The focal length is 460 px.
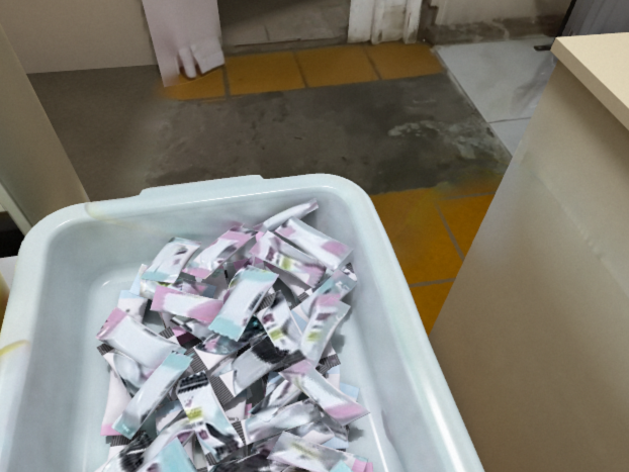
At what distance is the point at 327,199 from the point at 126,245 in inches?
7.36

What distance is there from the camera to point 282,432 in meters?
0.307

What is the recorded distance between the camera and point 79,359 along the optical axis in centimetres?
36.8

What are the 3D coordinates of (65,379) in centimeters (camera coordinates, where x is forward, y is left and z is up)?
(34.3, 18.7, -10.8)

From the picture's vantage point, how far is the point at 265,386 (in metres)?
0.360

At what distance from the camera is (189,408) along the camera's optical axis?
0.314 m

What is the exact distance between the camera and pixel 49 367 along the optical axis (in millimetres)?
328

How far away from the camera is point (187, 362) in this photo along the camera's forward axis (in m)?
0.328

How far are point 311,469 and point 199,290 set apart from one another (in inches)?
6.52

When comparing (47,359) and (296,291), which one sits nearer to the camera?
(47,359)

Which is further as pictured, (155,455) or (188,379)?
(188,379)

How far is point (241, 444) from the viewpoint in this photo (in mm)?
305

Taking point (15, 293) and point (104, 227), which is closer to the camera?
point (15, 293)

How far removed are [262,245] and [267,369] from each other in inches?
4.27

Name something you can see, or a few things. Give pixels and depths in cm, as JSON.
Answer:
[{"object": "wrapped sweet", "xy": [124, 427], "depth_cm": 31.3}]

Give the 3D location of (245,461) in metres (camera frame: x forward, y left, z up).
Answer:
(0.305, 0.046, -0.151)

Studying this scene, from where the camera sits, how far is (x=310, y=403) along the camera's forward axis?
1.085 ft
